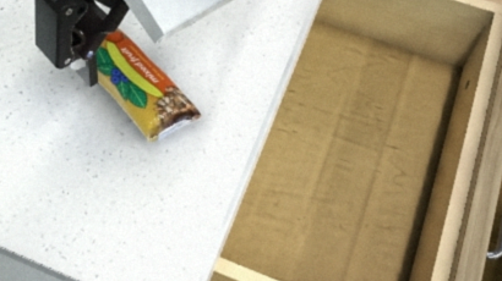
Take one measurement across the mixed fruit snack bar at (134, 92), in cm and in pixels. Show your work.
True size: about 4.3 cm
Edge pixels: (120, 106), (161, 69)
Size in the image = sqrt((161 - 120)^2 + (106 - 69)^2) = 55 px
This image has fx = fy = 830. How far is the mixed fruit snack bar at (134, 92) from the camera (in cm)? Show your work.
Depth = focal length * true size / size in the image = 830 * 4.3 / 55 = 64.9 cm
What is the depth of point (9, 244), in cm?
58.2
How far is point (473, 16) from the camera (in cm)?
80.9
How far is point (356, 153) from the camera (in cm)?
80.4
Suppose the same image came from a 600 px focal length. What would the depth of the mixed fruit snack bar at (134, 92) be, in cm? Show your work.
Depth = focal length * true size / size in the image = 600 * 4.3 / 55 = 46.9 cm
